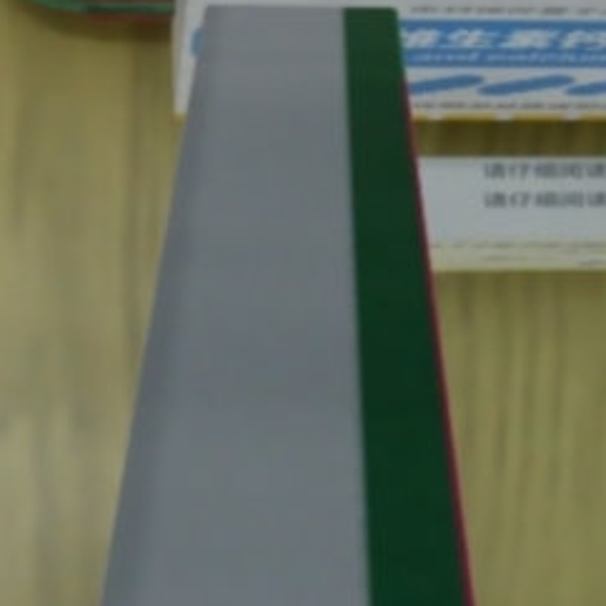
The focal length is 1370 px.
What is the depth value of the point at [156, 331]? -> 78 mm
Depth to the point at [196, 169], please. -> 94 mm
Does the gap between the lens and the point at [314, 482] exceed 100 mm? Answer yes or no. -> No
From the point at [156, 331], how far is the point at [339, 204]? -> 18 mm
If I'm looking through this camera, how far away is the point at [254, 191]? -> 92 mm
how far apart the point at [284, 311] and the point at [226, 176] -> 17 mm
Need depth of the point at [226, 176] from the camera. -> 93 mm
How far do you reckon the point at [254, 191] is from the point at [196, 169]? -> 5 mm
